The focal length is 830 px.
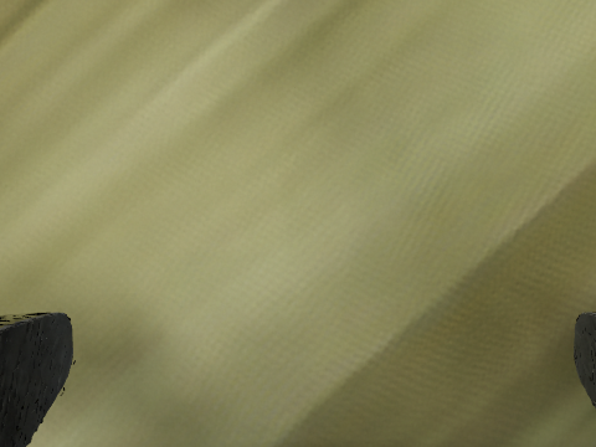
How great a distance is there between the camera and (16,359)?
0.13m

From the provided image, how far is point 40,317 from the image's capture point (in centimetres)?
14.1

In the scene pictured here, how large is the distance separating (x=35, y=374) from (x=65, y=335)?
1.4 cm

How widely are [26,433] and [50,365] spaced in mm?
13

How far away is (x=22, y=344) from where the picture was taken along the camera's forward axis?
0.438ft

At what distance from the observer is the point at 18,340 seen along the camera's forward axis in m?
0.13

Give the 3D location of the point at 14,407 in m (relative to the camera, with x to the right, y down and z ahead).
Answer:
(-0.044, 0.028, 0.130)

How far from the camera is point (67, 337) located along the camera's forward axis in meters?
0.15

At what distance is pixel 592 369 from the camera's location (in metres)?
0.14

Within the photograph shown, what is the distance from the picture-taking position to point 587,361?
14.4 centimetres

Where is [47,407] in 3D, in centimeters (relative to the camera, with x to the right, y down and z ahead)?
(-4.3, 3.2, 14.4)

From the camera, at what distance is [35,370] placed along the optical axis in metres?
0.14

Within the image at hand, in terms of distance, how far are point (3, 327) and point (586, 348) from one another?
9.7 cm

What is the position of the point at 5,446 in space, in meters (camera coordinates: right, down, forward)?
(-0.044, 0.034, 0.128)

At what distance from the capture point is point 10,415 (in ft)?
0.42
